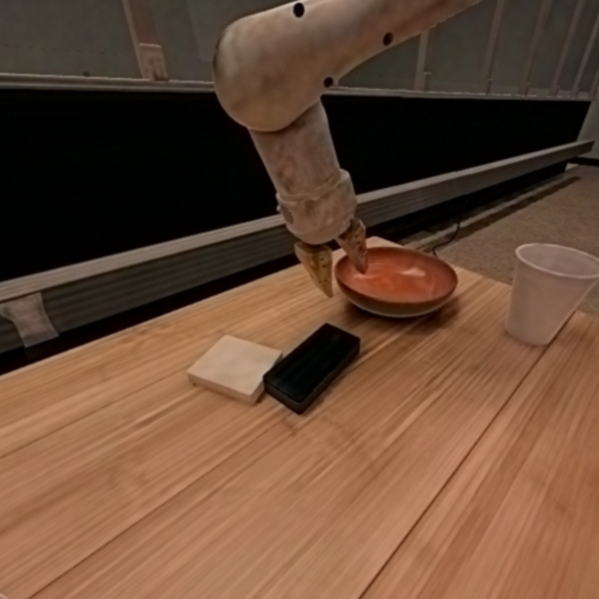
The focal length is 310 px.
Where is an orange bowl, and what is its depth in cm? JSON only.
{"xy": [385, 285], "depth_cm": 57.5}
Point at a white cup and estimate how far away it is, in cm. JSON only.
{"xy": [537, 276], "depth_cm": 39.3}
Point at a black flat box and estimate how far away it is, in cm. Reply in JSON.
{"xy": [290, 379], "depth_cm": 35.7}
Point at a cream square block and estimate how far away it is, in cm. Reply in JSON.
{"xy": [236, 379], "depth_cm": 36.6}
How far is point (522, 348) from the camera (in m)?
0.44
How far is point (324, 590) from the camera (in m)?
0.22
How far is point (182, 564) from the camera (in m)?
0.23
